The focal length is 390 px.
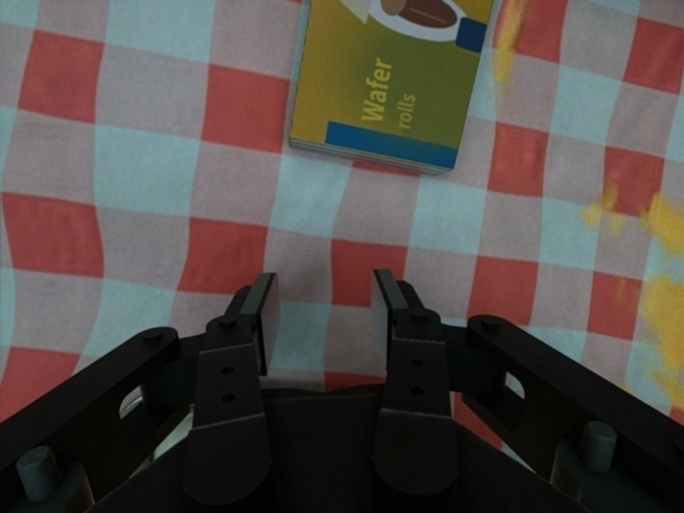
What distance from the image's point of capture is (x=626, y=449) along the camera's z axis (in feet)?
0.227

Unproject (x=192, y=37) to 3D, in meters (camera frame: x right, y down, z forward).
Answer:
(-0.081, -0.119, 0.214)

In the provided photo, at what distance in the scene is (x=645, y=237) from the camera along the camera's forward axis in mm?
261

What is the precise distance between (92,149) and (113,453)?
0.180m

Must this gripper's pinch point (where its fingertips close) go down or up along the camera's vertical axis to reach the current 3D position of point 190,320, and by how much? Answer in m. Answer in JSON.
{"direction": "down", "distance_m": 0.020}

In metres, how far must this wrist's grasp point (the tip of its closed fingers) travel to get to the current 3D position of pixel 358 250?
0.087

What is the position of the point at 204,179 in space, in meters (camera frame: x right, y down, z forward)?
(-0.076, -0.043, 0.220)

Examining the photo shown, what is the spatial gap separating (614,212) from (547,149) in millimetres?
63

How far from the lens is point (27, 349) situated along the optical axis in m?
0.213

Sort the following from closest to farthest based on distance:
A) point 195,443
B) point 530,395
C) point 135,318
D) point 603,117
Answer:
point 195,443
point 530,395
point 135,318
point 603,117

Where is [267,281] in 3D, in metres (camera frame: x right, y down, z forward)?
(-0.027, 0.009, 0.141)

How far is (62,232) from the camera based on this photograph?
0.211 metres

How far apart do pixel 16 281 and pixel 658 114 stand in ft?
1.300

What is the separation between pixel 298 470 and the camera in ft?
0.212

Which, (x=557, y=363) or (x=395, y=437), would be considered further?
(x=557, y=363)

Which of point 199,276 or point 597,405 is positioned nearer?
point 597,405

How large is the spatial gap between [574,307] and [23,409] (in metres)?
0.280

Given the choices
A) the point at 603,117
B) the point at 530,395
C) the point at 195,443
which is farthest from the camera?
the point at 603,117

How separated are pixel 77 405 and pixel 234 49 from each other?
0.200m

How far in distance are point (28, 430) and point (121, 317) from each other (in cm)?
15.9

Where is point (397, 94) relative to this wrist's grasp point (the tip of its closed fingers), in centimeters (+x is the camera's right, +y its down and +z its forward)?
(3.5, -10.1, 5.5)

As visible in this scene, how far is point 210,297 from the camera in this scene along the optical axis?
22.4 centimetres

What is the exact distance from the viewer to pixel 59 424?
0.074 meters

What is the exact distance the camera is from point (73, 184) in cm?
21.0

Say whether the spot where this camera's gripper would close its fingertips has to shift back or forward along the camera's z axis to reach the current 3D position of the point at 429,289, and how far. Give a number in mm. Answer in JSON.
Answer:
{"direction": "forward", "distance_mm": 91}

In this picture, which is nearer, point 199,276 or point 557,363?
point 557,363

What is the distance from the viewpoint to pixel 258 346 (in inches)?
4.71
